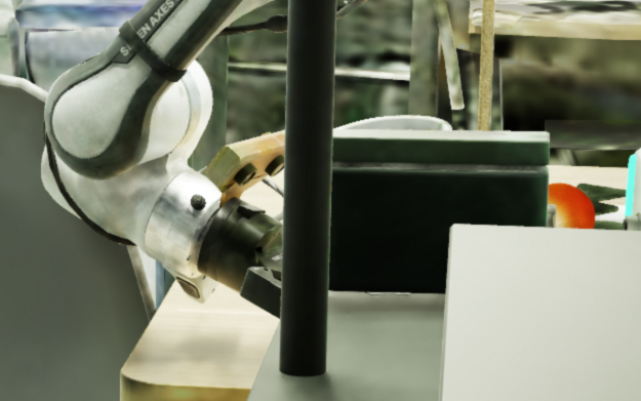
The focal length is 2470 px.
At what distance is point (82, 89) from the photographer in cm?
212.1

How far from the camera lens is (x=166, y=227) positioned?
220.1 centimetres

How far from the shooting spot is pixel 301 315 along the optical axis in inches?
64.96

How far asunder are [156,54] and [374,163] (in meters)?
0.30

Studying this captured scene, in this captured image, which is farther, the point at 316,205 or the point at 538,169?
the point at 538,169

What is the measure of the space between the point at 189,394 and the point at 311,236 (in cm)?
51.4

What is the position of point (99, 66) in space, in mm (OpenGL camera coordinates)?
(-189, 115, -2116)

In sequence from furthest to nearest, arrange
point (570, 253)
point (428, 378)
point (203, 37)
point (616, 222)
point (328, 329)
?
point (616, 222) > point (203, 37) > point (328, 329) > point (428, 378) > point (570, 253)

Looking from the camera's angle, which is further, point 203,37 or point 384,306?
point 203,37

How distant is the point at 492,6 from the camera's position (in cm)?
256.8

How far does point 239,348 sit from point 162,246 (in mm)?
124

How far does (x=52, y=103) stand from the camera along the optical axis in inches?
84.09

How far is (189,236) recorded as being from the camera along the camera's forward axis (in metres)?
2.19

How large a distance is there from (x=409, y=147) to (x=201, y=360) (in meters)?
0.43

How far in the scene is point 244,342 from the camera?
2280 mm

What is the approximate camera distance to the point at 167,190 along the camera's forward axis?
2.21 metres

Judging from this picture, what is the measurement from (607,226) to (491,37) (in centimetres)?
30.8

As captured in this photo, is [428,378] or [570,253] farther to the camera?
[428,378]

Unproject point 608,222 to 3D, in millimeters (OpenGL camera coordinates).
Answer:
(324, -24, -2791)

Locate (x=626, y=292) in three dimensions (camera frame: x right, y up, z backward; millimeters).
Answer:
(177, -53, -1440)

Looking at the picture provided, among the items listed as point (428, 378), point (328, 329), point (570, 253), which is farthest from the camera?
point (328, 329)

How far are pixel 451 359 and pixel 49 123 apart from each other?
92.1 cm

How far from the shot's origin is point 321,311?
1.66 m
